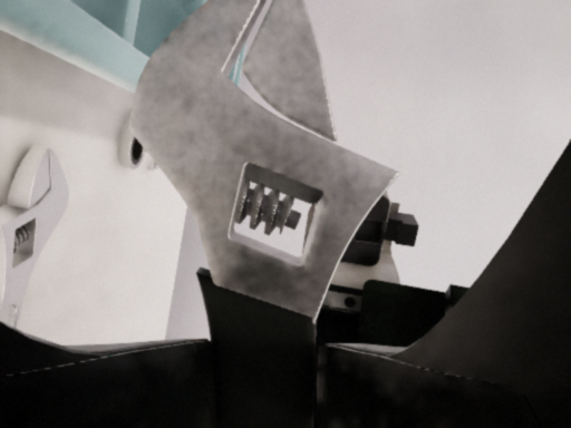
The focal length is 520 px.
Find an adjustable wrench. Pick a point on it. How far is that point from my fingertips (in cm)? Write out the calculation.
Where the fingertips would meet: at (262, 339), depth ≈ 10.6 cm
Adjustable wrench: at (184, 88), depth ≈ 9.4 cm
Forward = object depth - fingertip depth = 9.4 - 10.6 = -1.2 cm
Right of the fingertips ≈ -1.4 cm
Down from the fingertips ≈ -4.9 cm
Total distance = √(forward² + right² + down²) = √((-1.2)² + (-1.4)² + (-4.9)²) = 5.2 cm
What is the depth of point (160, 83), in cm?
9.4
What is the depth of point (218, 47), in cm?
9.4
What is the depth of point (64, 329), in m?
0.381
